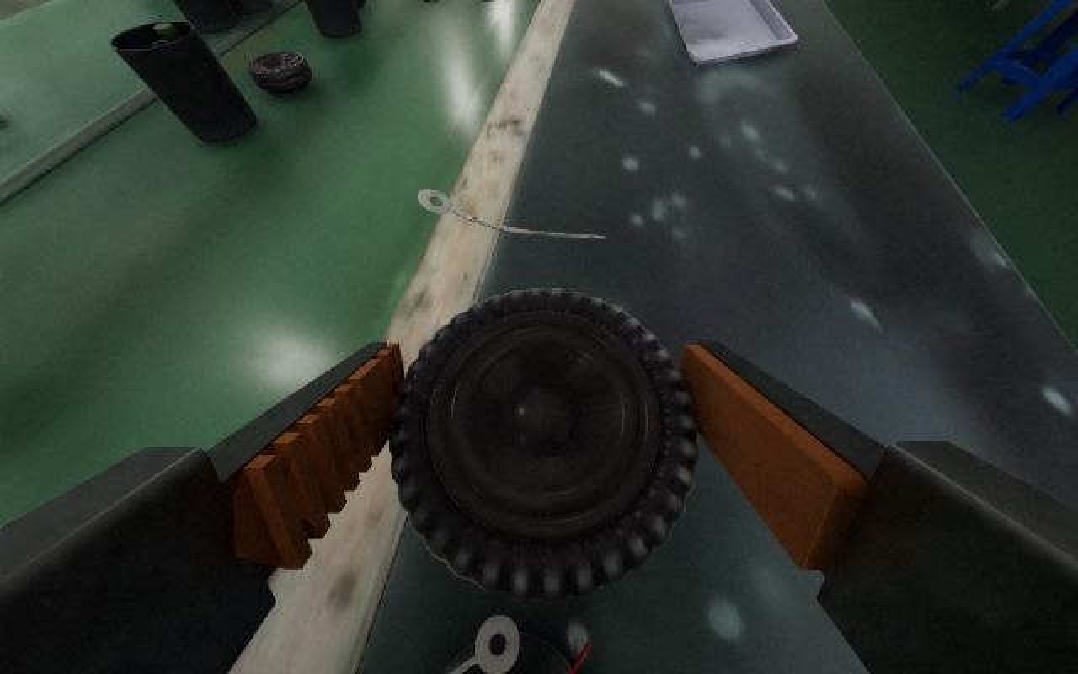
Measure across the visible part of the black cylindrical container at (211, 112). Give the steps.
Real size ~ 6.3 cm
Opposite edges: (162, 102), (213, 54)
Apparent size = sqrt((213 - 162)**2 + (102 - 54)**2) = 70 px
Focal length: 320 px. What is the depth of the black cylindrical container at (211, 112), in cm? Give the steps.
Depth = focal length * real size / apparent size = 320 * 6.3 / 70 = 28.8 cm
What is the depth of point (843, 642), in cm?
11.8
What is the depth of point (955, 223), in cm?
22.3
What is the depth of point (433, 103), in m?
0.354
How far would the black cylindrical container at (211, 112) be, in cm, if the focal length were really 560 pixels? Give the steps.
Depth = focal length * real size / apparent size = 560 * 6.3 / 70 = 50.4 cm
